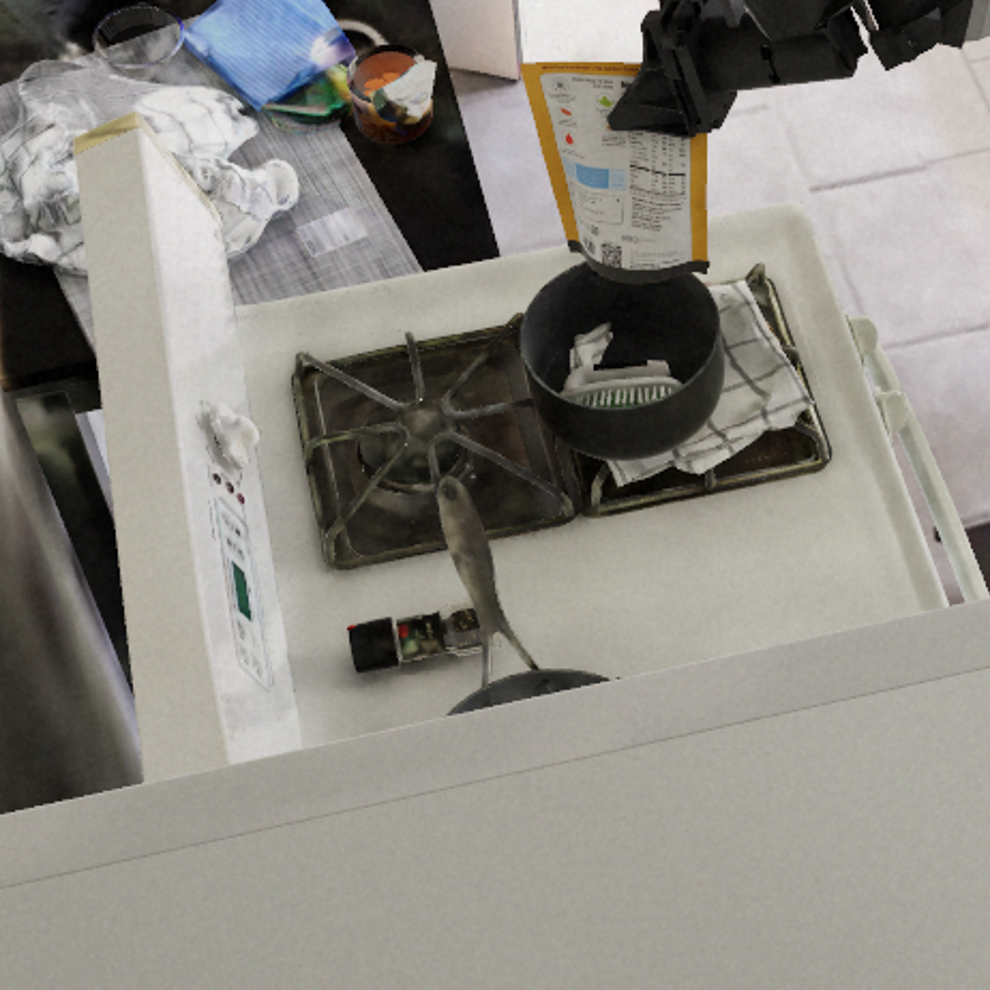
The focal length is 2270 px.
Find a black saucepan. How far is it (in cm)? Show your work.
Position in the image: (648, 431)
Edge pixels: (522, 361), (723, 361)
Apparent span = 723 - 522 = 201 px
True span ~ 16.8 cm
Depth = focal length * true span / apparent span = 2270 * 16.8 / 201 = 189.7 cm
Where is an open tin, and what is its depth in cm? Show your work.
Position in the image: (384, 125)
Edge pixels: (391, 45), (391, 143)
Apparent span = 143 - 45 = 98 px
True span ~ 10.3 cm
Depth = focal length * true span / apparent span = 2270 * 10.3 / 98 = 238.6 cm
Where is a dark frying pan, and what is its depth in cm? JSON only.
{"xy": [455, 515], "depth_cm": 177.2}
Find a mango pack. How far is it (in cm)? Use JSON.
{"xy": [618, 183], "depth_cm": 176.6}
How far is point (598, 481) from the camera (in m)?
1.890
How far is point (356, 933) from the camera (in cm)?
104.1
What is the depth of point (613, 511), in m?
1.914
